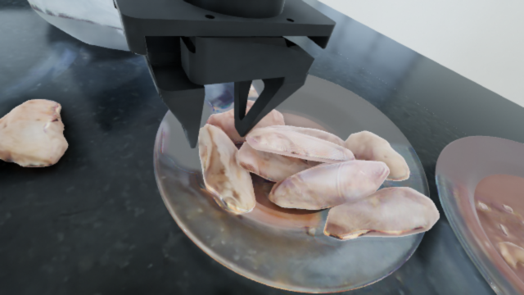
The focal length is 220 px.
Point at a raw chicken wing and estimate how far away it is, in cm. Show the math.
Location: (341, 178)
Opposite edges: (268, 196), (389, 172)
Span in pixels = sqrt((389 - 268)**2 + (196 - 172)**2) = 123 px
Physical span ~ 9.4 cm
Distance = focal length * physical span / span in pixels = 220 * 9.4 / 123 = 16.8 cm
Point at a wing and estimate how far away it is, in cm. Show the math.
Location: (237, 189)
Opposite edges: (203, 178), (238, 163)
Span in pixels = sqrt((238 - 203)**2 + (178 - 163)**2) = 38 px
Physical span ~ 2.9 cm
Distance = focal length * physical span / span in pixels = 220 * 2.9 / 38 = 16.8 cm
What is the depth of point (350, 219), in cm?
15.2
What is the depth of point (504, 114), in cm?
34.7
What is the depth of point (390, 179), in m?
0.188
